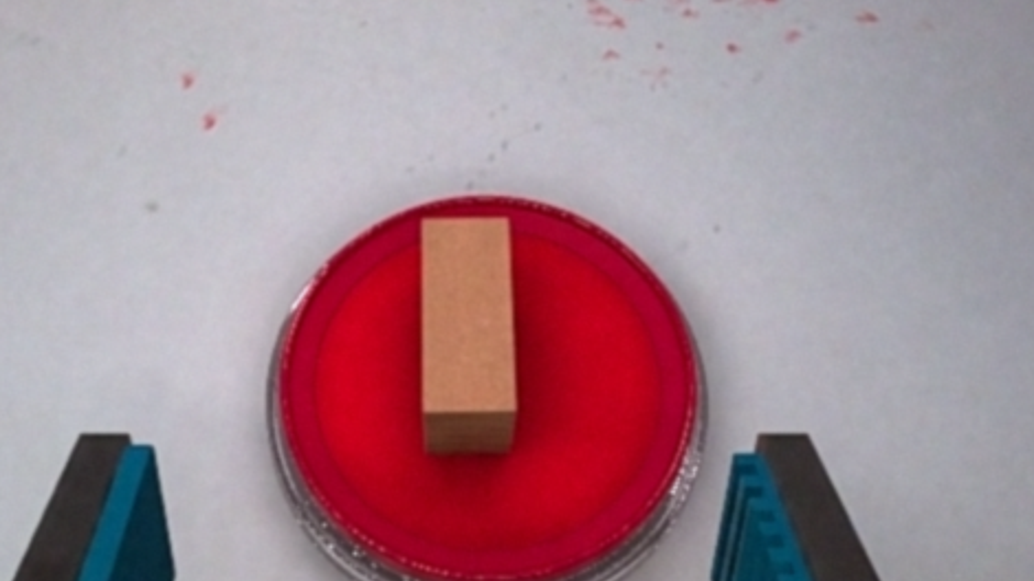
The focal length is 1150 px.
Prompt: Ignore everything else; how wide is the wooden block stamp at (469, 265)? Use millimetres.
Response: 15 mm.

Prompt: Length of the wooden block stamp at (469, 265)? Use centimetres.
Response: 4.0 cm.

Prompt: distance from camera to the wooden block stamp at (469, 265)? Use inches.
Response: 7.5 in.

